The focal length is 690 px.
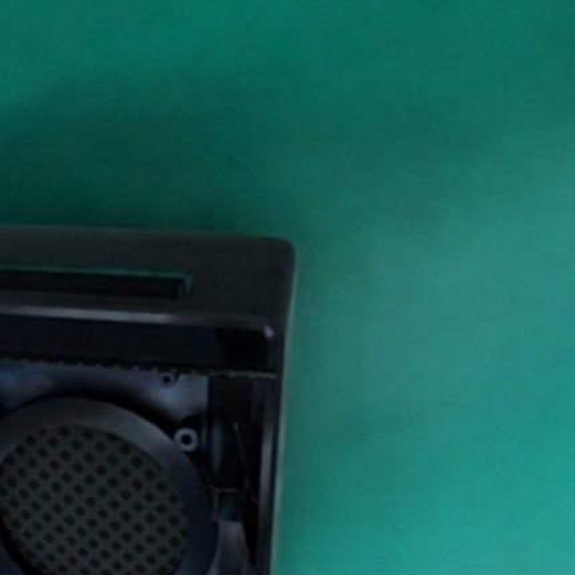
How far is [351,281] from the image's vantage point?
16.5 cm

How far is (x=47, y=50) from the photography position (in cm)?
15.7

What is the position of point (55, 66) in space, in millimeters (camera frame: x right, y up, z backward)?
(-56, 55, -157)

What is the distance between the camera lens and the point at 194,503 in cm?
16.3

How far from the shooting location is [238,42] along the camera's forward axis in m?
0.156

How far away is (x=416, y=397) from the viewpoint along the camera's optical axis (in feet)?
0.555

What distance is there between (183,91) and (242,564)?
0.119m

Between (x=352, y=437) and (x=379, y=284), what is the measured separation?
0.040 meters

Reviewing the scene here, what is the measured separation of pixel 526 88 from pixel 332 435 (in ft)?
0.323

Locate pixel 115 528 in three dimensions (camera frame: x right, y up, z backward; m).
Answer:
(-0.046, -0.063, -0.171)

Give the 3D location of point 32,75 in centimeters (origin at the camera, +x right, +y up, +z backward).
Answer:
(-6.2, 5.3, -15.8)

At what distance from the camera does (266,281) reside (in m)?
0.110

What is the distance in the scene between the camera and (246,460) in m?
0.133

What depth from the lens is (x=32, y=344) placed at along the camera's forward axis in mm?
108

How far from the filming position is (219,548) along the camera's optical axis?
17.0cm
